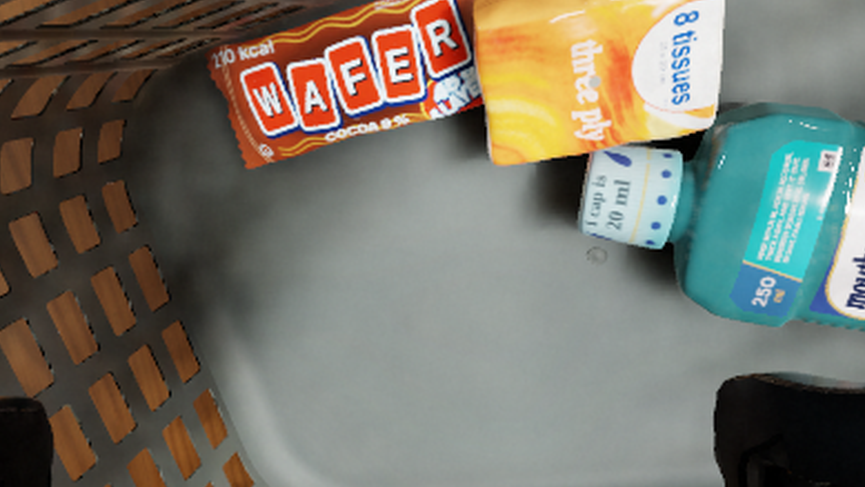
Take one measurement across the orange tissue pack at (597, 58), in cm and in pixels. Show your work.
Physical size ≈ 7.4 cm
Opposite edges: (478, 80), (722, 37)
Size in the image = sqrt((722 - 478)^2 + (80 - 37)^2) = 248 px
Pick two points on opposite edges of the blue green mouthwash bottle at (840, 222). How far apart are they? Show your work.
Physical size ≈ 6.7 cm
Opposite edges: (825, 324), (857, 120)
Size in the image = sqrt((857 - 825)^2 + (324 - 120)^2) = 206 px
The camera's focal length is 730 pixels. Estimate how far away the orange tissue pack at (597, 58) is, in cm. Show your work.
Distance from the camera = focal length * physical size / size in the image = 730 * 7.4 / 248 = 21.8 cm
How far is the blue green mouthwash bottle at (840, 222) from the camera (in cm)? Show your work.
Distance from the camera = focal length * physical size / size in the image = 730 * 6.7 / 206 = 23.7 cm
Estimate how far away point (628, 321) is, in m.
0.297
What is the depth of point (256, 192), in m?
0.311
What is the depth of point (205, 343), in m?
0.336
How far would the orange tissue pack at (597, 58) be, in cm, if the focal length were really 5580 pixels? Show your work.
Distance from the camera = focal length * physical size / size in the image = 5580 * 7.4 / 248 = 166.5 cm
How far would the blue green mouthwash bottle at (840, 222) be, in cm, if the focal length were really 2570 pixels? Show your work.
Distance from the camera = focal length * physical size / size in the image = 2570 * 6.7 / 206 = 83.6 cm
